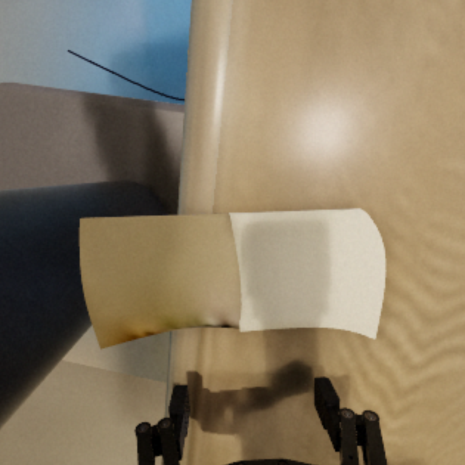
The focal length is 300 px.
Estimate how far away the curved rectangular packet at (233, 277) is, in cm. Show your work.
Physical size ≈ 17.2 cm
Opposite edges: (82, 283), (384, 273)
Apparent size = √((384 - 82)² + (283 - 273)²) = 302 px
Distance from the camera = focal length × physical size / apparent size = 300 × 17.2 / 302 = 17.1 cm
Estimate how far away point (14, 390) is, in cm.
17.6
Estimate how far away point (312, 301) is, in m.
0.170
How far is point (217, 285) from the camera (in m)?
0.170
